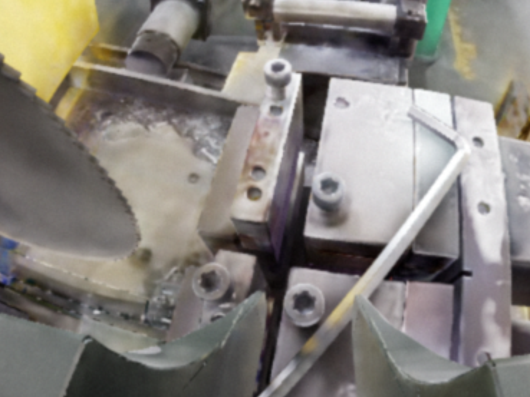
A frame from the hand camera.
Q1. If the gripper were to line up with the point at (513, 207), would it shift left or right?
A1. right

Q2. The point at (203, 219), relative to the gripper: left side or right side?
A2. left

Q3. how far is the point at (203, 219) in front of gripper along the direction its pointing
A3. 7.3 cm

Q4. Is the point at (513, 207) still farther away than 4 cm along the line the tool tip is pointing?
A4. yes

